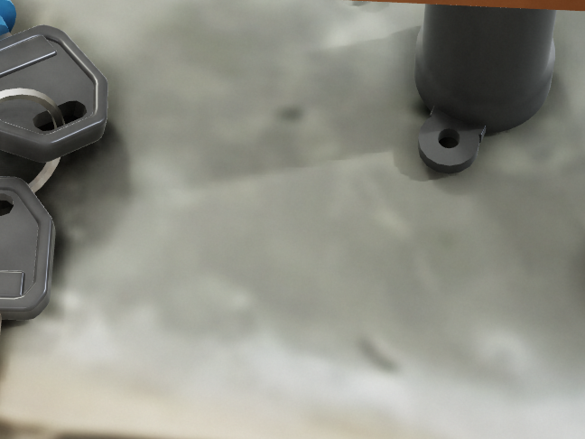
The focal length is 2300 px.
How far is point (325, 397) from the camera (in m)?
0.370
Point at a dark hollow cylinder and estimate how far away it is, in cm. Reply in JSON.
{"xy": [487, 74], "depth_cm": 37.7}
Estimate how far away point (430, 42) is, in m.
0.380
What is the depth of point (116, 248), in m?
0.382
